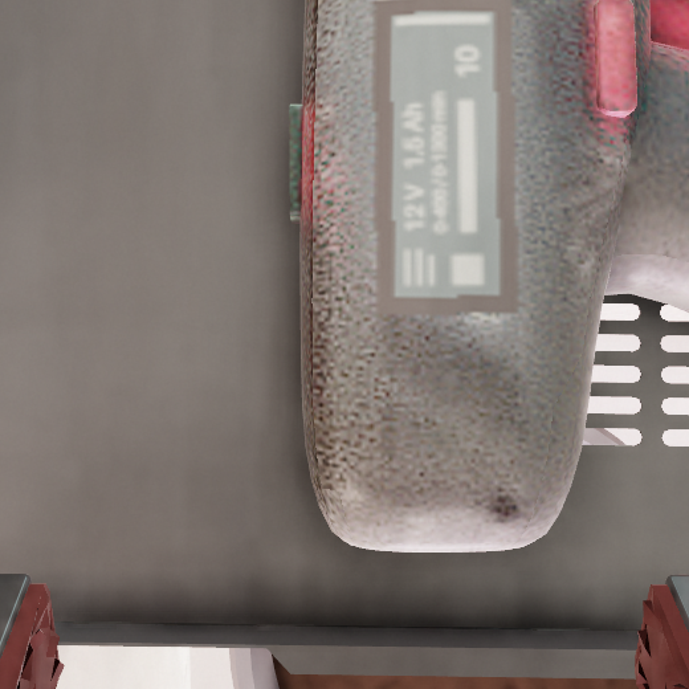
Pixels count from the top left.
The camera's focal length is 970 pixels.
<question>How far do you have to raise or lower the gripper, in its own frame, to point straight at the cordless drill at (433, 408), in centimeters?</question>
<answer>up: 0.9 centimetres</answer>
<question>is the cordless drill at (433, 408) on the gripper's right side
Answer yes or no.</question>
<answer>yes</answer>
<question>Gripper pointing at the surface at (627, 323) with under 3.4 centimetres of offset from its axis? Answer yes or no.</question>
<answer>no</answer>
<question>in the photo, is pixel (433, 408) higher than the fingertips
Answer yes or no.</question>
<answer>yes</answer>
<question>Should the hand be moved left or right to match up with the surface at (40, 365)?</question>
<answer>left</answer>
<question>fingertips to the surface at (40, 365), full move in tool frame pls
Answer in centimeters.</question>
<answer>left: 6.7 centimetres, down: 1.3 centimetres, forward: 8.9 centimetres</answer>
